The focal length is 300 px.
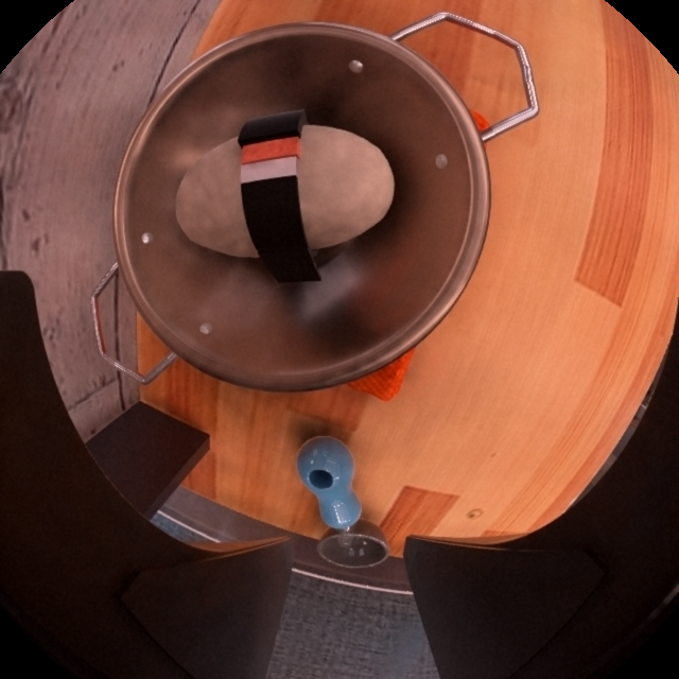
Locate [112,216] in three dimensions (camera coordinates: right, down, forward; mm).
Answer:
(-68, -37, 66)

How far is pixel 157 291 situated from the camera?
75mm

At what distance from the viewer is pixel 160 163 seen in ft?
0.22

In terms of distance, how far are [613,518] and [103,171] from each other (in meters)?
0.15

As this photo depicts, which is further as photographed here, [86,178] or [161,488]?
[161,488]

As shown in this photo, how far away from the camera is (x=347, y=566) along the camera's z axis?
0.13 metres

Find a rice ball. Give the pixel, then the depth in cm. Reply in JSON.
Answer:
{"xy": [227, 197], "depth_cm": 6.1}

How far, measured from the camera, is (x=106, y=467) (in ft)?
0.30

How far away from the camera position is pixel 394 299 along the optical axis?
0.07 meters

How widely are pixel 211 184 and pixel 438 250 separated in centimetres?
5.7

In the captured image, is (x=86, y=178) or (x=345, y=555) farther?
(x=345, y=555)

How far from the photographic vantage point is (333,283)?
8.6 centimetres

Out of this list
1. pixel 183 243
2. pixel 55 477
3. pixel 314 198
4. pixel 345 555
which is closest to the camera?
pixel 55 477

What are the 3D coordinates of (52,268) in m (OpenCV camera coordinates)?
(-0.097, -0.024, 0.065)

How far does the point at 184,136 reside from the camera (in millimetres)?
67

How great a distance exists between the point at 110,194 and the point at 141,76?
4.9cm

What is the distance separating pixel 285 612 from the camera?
4.66 inches

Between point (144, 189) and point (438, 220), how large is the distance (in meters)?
0.09
